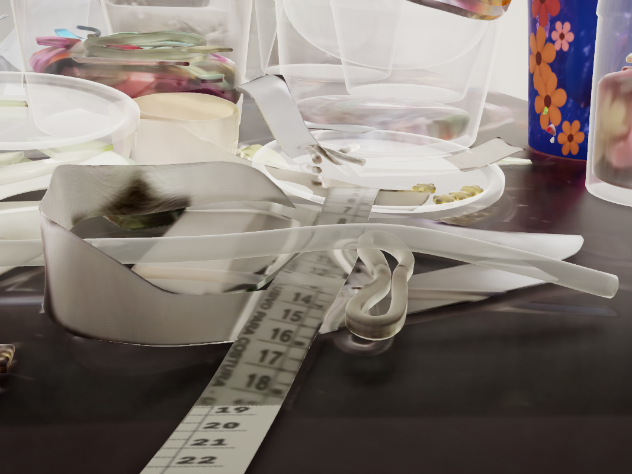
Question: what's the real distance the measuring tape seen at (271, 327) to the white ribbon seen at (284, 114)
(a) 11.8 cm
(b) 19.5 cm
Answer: b

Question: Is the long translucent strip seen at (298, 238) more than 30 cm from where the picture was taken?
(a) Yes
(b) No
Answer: b

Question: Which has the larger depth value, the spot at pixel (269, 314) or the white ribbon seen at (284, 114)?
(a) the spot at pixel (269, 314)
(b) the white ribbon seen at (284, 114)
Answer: b

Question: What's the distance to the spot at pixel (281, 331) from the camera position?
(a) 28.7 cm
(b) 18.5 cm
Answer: b

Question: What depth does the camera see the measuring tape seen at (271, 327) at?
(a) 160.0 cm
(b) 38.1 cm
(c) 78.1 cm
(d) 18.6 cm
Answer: d

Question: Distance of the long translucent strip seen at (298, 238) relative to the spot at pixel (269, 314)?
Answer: 2.4 cm

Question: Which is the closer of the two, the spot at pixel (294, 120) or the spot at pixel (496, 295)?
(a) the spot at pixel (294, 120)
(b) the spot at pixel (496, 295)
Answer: b

